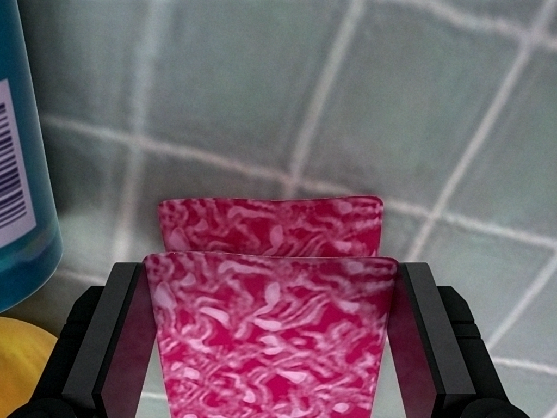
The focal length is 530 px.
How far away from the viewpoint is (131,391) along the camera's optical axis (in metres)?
0.107

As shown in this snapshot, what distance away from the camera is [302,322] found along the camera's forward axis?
12.8 cm

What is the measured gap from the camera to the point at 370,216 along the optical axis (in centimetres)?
13.5

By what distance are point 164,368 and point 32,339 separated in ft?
0.115

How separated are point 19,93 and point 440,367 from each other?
9.0cm

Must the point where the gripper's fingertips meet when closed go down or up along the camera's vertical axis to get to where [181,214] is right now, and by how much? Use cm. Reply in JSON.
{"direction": "up", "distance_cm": 2.0}

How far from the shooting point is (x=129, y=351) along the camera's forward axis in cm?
10.5

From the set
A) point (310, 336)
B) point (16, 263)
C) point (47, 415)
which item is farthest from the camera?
point (310, 336)

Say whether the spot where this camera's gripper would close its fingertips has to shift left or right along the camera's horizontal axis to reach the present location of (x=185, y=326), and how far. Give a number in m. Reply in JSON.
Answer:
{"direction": "left", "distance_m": 0.021}

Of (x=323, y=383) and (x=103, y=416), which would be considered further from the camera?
(x=323, y=383)

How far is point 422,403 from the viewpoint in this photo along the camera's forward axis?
0.097m

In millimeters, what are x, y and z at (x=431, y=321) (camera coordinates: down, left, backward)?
(22, -30, -102)

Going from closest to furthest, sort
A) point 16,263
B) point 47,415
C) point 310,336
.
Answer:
1. point 47,415
2. point 16,263
3. point 310,336

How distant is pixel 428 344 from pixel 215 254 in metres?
0.048

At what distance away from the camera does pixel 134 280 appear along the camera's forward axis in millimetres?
112

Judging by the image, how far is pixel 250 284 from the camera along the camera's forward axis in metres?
0.121

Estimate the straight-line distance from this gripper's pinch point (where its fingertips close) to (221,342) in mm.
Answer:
20

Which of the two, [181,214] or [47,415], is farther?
[181,214]

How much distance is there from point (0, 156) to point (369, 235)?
0.288ft

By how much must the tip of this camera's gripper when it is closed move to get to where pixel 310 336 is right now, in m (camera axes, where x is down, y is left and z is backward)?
(0.011, -0.010, -0.008)

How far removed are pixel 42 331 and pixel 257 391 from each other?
0.201ft

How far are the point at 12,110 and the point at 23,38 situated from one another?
14mm

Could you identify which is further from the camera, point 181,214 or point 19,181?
point 181,214

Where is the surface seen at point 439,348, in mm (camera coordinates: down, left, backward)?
(25, -29, -97)

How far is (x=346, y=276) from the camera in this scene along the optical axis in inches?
4.69

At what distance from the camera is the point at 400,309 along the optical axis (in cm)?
11.5

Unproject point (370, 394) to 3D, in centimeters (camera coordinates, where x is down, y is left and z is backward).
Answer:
(5.1, -2.5, -14.4)
